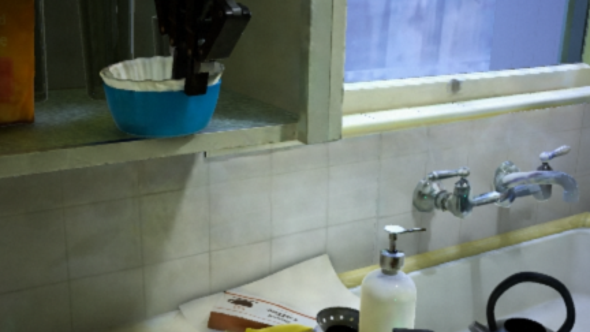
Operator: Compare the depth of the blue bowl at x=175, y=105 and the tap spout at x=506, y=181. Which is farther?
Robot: The tap spout.
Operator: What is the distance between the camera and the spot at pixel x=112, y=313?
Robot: About 1.08 meters.
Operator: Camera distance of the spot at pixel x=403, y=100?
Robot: About 1.35 meters.
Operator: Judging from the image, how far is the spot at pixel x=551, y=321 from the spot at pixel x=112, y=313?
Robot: About 0.91 meters.
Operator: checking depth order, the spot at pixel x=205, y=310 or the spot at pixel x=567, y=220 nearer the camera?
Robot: The spot at pixel x=205, y=310.
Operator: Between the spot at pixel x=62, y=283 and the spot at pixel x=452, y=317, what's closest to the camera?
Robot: The spot at pixel x=62, y=283.
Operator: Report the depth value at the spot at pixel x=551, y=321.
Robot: About 1.50 meters.
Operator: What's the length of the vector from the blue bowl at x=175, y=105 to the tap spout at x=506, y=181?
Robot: About 0.78 meters.
